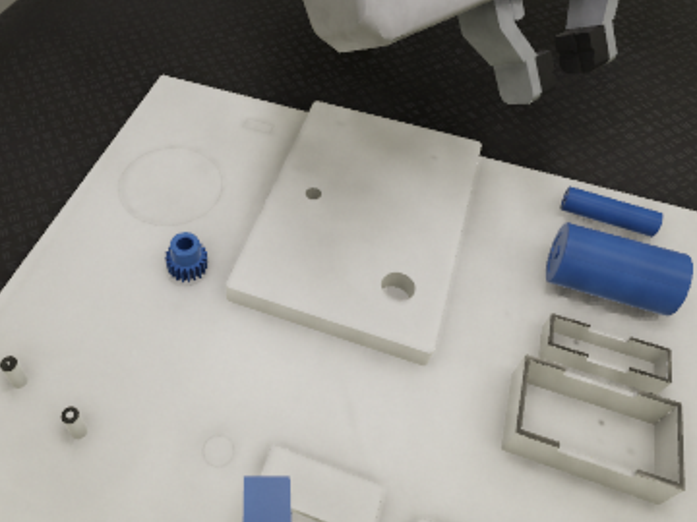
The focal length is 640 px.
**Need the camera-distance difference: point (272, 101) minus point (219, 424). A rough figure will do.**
My estimate is 14 centimetres.

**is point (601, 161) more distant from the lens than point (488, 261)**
Yep

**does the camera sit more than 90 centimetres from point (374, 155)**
Nope

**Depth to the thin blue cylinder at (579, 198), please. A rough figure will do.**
About 38 centimetres from the camera.

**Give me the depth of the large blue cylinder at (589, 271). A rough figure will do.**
34 centimetres or so.

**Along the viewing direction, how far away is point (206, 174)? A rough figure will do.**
Maybe 38 centimetres.

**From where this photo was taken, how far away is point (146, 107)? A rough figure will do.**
Point (146, 107) sits about 41 centimetres away.

